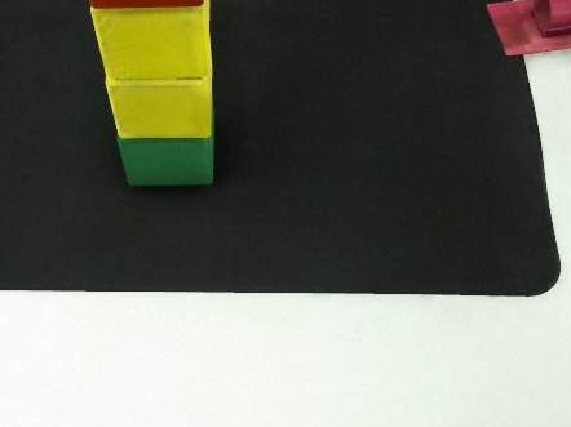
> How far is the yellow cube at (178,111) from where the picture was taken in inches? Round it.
17
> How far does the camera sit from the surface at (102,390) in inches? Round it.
18
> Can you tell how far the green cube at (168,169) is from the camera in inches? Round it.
19
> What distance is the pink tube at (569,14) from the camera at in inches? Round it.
22
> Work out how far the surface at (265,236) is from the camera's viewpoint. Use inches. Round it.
19
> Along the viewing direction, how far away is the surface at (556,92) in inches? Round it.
22
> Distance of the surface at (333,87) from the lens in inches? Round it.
21
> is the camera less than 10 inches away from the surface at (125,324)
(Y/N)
N
